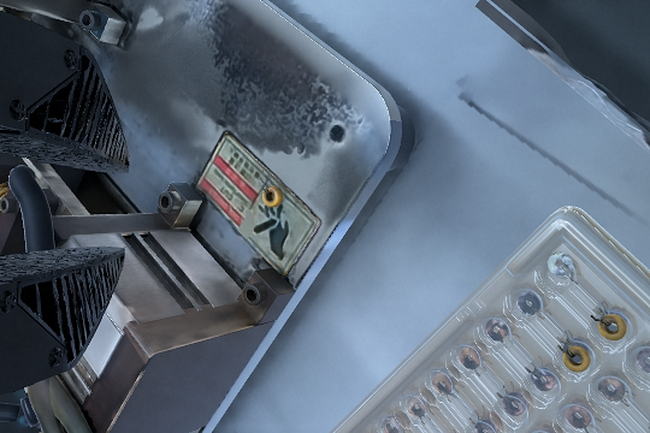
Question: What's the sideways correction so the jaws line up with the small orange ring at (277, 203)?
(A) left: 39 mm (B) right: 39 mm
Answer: B

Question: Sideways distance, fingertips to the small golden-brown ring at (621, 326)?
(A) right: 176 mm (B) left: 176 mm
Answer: A

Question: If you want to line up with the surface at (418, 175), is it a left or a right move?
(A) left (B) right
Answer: B

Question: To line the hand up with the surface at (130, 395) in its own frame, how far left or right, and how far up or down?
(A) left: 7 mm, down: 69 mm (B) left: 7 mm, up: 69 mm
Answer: A

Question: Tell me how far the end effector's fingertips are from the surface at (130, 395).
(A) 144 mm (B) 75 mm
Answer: B

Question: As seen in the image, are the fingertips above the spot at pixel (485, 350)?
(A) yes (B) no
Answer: A

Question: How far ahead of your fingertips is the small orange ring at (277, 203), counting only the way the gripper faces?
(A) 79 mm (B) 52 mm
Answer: A

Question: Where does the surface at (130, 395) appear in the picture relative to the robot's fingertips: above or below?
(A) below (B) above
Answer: A

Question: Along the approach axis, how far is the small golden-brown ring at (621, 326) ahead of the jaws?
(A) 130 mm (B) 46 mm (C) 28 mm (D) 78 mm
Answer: B

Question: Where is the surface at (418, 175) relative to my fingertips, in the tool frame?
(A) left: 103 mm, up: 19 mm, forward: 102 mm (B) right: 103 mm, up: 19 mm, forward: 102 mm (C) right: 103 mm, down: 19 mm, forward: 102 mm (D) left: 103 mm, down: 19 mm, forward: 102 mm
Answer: B

